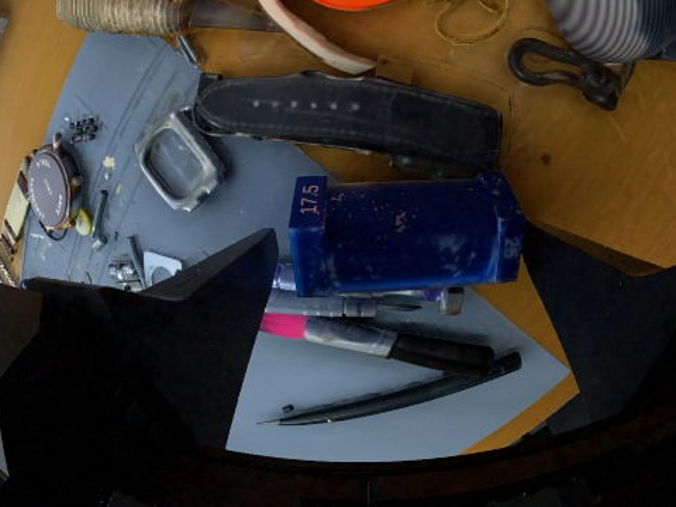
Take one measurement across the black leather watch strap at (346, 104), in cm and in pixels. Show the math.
Physical size ≈ 2.5 cm
Opposite edges: (339, 149), (352, 77)
Size in the image = √((352 − 339)² + (149 − 77)²) = 73 px
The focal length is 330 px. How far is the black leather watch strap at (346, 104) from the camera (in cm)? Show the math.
Depth = focal length × physical size / size in the image = 330 × 2.5 / 73 = 11.3 cm
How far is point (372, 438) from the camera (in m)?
0.17
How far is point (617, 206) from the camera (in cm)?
13.1
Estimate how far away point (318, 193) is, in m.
0.10
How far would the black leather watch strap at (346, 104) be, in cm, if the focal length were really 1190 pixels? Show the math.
Depth = focal length × physical size / size in the image = 1190 × 2.5 / 73 = 40.8 cm
